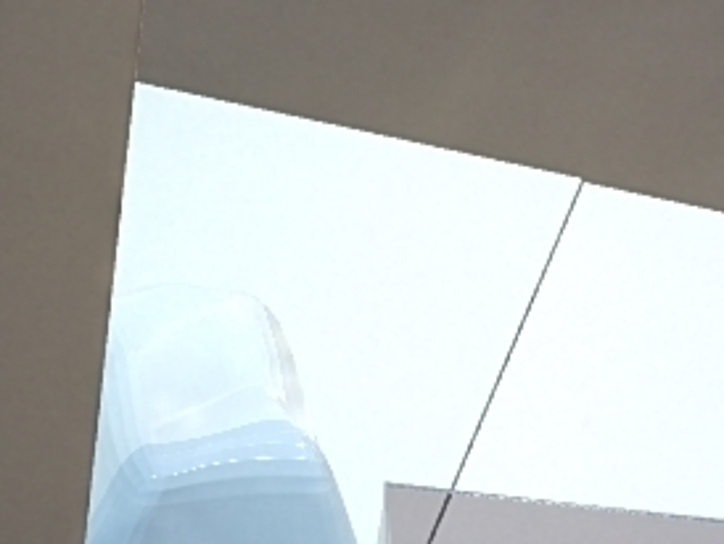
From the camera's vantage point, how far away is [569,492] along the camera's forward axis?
1.14 meters

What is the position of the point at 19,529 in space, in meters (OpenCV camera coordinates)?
(-0.047, 0.035, 0.689)

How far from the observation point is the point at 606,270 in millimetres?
1229

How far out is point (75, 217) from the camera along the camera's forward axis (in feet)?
2.18

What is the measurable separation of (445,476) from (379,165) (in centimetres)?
14.9

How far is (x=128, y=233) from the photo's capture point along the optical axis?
1215mm

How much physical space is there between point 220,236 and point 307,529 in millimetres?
384

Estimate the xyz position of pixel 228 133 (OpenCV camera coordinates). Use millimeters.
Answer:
(-34, -35, 1268)

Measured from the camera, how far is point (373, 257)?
4.003 ft

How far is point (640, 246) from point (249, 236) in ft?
0.32

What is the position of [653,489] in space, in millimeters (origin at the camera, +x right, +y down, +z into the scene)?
(67, 50, 1140)

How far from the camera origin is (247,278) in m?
1.20

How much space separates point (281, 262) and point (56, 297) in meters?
0.54

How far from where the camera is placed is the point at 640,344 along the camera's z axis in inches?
47.19

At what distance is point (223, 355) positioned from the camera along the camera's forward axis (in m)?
0.86

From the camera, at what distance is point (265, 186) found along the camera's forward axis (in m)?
1.25

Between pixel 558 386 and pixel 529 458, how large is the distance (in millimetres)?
35

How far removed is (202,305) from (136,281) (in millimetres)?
320

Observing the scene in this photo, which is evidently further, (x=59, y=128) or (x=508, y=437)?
(x=508, y=437)
